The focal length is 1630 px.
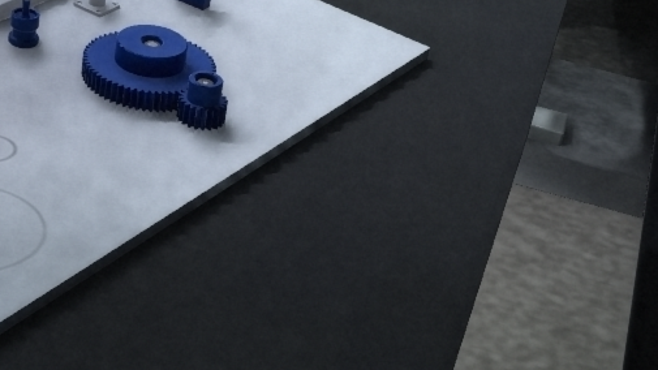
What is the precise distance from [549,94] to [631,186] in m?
0.269

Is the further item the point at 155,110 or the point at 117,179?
the point at 155,110

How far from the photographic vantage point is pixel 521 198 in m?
2.284

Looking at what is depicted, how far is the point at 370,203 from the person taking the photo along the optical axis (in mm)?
717

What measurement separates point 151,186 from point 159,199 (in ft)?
0.033

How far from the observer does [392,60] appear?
0.826m

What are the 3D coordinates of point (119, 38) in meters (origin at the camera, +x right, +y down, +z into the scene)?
(-0.097, -0.068, 0.750)

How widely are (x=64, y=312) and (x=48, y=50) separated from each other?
198 mm

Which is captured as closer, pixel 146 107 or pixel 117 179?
pixel 117 179

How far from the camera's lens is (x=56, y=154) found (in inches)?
27.33

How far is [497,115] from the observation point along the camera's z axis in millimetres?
810

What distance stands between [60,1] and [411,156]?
199 mm

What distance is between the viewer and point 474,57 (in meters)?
0.860

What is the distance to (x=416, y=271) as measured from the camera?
0.678 metres

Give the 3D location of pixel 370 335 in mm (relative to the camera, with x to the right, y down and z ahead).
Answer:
(16, 59, 634)

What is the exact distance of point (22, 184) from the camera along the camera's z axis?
2.197ft
